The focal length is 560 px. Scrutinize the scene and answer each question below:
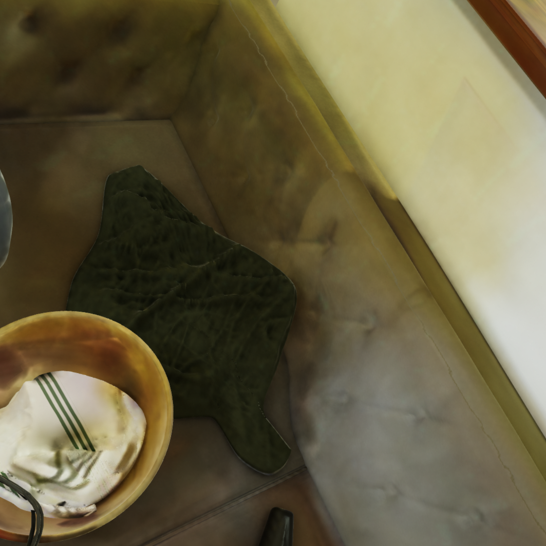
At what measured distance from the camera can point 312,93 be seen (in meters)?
1.095

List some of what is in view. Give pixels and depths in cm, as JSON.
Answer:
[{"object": "dark blanket", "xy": [209, 295], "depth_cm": 99.1}, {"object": "dark elongated block", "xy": [272, 544], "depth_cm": 83.1}]

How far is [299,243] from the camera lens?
102.3 cm

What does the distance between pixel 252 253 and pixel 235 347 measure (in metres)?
0.189

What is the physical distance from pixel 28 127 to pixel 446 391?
901 mm

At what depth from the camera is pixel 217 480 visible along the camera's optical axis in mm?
887

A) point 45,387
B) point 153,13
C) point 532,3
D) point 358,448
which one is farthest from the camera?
point 153,13

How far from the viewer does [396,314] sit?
34.69 inches

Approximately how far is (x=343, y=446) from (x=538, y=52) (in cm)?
65.5

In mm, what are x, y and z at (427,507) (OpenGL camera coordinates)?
(235, -357, -857)

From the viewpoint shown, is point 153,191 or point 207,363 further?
point 153,191

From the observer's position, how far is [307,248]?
1008mm

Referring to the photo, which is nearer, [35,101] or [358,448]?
[358,448]

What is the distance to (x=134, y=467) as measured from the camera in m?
0.761

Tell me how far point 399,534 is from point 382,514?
3.8cm

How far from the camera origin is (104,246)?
98.8cm

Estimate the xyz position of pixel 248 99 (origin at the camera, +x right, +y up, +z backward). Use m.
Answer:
(-0.047, 0.336, -1.080)

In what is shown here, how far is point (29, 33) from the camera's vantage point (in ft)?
3.144
